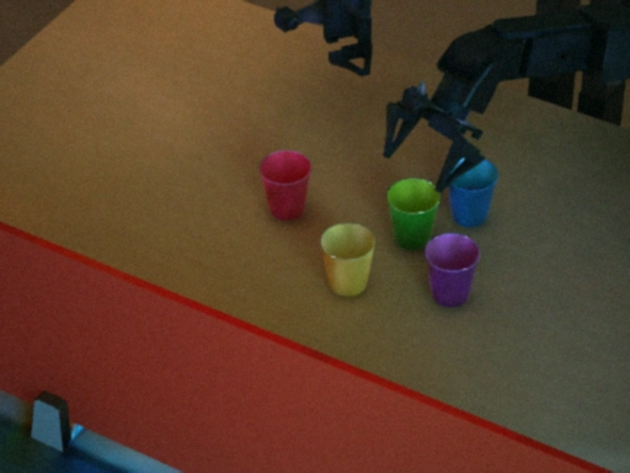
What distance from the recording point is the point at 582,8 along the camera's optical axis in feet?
8.619

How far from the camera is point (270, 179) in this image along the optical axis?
2.700 metres

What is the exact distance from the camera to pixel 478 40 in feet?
8.284

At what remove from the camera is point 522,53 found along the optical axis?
8.457 feet

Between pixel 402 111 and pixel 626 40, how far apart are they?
33.4 cm

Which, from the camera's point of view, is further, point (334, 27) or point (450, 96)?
point (334, 27)

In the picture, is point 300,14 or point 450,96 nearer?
point 450,96

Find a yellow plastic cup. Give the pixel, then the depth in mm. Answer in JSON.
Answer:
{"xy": [353, 255], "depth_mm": 2597}

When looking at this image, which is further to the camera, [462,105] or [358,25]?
[358,25]

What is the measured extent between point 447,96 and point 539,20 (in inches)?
7.33

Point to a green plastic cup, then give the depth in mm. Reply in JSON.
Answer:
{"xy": [417, 211], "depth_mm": 2665}

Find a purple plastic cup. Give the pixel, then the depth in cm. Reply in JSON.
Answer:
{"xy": [450, 282], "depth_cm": 251.2}

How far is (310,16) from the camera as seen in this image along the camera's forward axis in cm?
270.3

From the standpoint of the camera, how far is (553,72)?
259.9 cm

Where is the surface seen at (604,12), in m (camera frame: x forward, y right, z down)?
(2.616, 0.415, -0.320)

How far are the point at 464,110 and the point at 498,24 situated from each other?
0.133 meters

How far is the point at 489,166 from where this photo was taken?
2.662m

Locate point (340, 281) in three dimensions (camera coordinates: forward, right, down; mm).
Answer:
(2553, 35, 63)

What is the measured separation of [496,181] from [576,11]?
0.270 meters

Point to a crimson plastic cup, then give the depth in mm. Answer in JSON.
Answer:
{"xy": [284, 170], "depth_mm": 2705}

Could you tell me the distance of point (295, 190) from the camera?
2.647m
